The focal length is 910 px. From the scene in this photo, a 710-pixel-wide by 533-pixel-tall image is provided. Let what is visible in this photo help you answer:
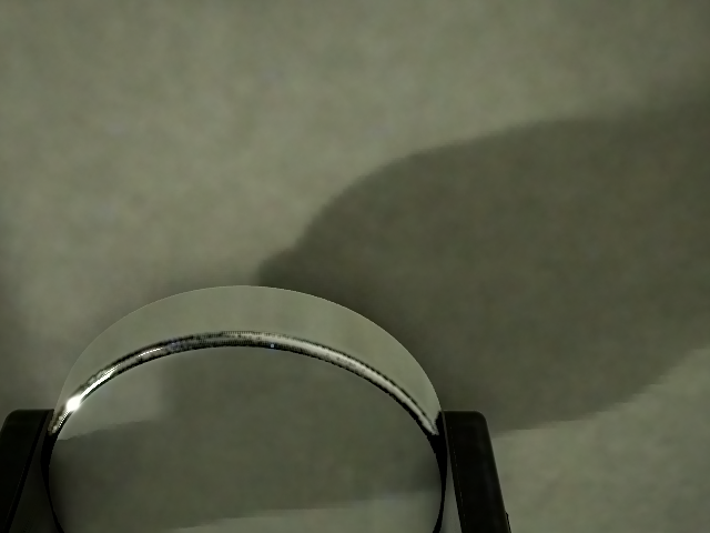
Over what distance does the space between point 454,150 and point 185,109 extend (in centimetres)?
4.4

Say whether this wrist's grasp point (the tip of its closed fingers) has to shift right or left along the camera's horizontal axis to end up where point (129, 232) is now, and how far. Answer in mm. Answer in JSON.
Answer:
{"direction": "left", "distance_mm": 22}

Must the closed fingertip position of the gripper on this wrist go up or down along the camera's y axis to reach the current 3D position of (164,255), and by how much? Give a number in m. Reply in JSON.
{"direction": "up", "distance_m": 0.029}

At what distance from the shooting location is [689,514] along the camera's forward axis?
0.645 feet

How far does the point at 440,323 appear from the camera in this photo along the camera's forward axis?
0.554 ft

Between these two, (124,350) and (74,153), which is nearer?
(124,350)

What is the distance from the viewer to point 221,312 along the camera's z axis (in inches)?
5.05

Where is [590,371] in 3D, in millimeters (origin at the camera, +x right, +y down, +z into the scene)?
(45, 20, 175)

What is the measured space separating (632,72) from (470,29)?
1.05 inches

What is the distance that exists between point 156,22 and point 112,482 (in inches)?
2.76

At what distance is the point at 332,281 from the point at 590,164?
49 millimetres

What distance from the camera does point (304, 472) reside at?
138 millimetres

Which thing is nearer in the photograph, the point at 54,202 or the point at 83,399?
the point at 83,399

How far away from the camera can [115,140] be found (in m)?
0.148

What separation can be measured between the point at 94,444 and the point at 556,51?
0.301ft

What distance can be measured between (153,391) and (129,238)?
39 mm

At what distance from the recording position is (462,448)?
0.137 meters

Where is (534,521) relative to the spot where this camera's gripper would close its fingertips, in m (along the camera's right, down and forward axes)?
(0.056, 0.028, 0.042)

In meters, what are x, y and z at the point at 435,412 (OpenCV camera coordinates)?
(0.012, 0.022, 0.139)

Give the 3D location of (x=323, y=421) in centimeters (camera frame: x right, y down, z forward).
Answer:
(-0.5, 2.2, 13.2)

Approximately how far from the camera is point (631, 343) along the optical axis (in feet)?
0.565

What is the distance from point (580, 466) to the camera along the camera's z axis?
0.189m

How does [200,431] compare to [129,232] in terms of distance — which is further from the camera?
[129,232]

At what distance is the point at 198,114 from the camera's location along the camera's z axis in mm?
146

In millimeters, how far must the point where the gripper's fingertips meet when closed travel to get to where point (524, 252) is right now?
56
